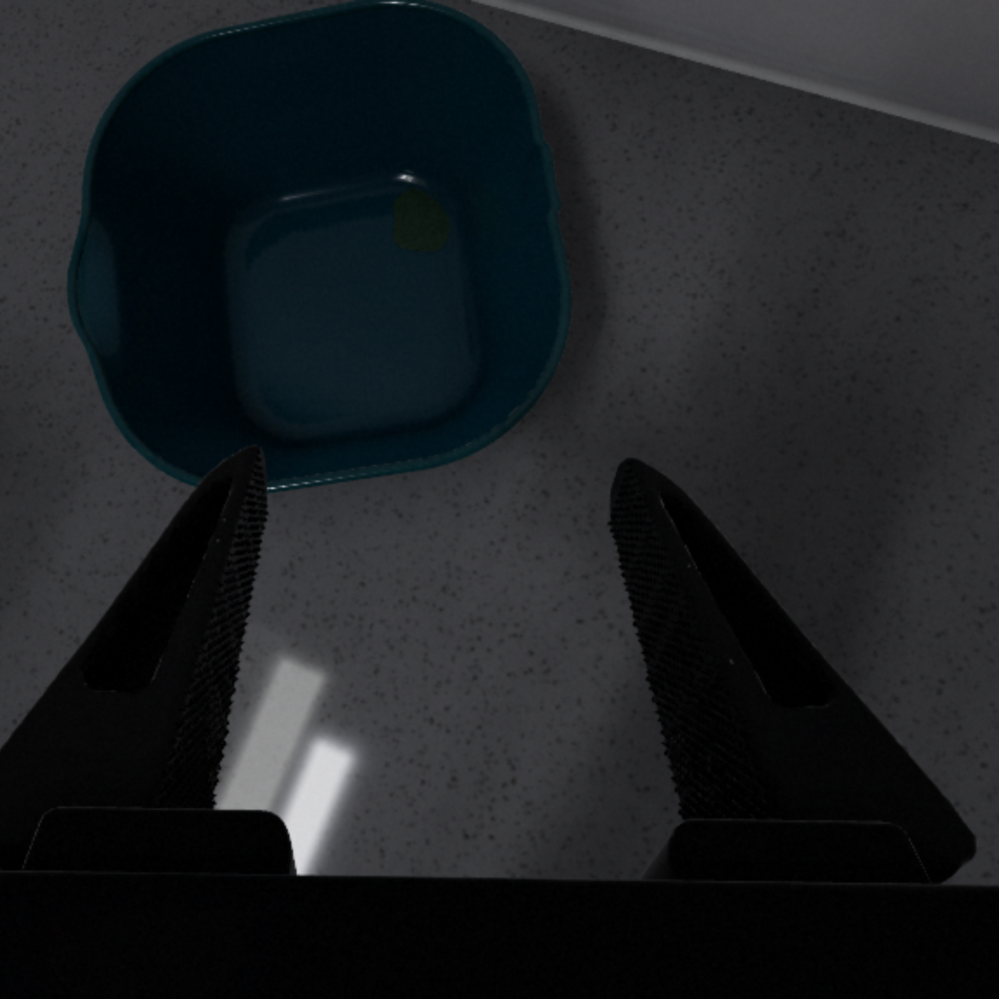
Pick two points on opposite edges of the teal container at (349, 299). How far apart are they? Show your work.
Physical size ≈ 22.4 cm
Opposite edges: (65, 283), (561, 209)
Apparent size = √((561 - 65)² + (283 - 209)²) = 501 px
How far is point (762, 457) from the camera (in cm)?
36.3
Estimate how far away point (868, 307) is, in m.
0.368
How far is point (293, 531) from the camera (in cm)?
38.3
